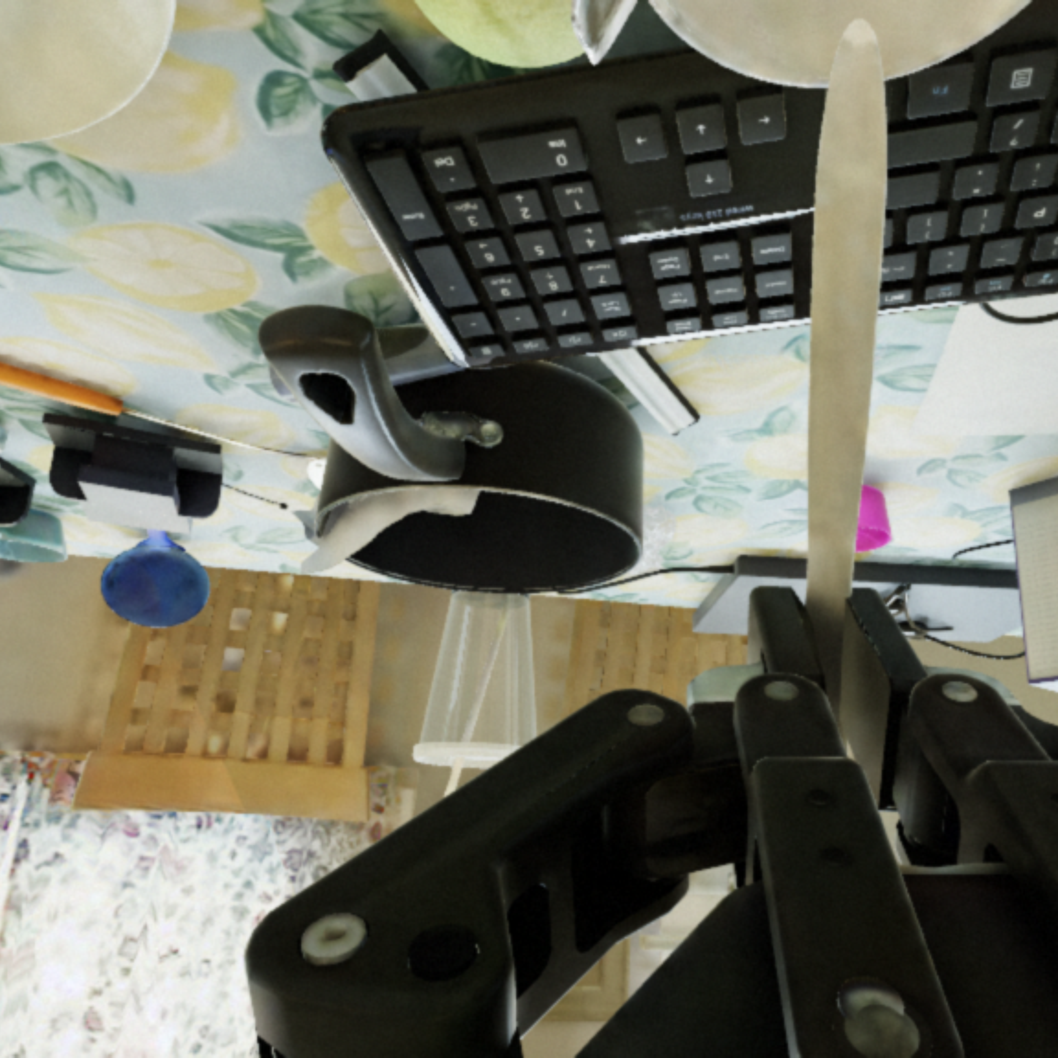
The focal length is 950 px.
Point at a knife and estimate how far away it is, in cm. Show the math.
Position in the image: (844, 291)
Edge pixels: (808, 384), (872, 387)
Apparent span = sqrt((872 - 808)^2 + (387 - 384)^2) = 64 px
Physical span: about 1.0 cm
Depth = focal length * physical span / apparent span = 950 * 1.0 / 64 = 14.8 cm
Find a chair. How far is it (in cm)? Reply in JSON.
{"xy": [320, 781], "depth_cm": 152.6}
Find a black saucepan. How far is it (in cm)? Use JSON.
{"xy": [522, 524], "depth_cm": 64.3}
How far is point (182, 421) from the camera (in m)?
0.596
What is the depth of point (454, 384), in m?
0.476
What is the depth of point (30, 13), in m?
0.290
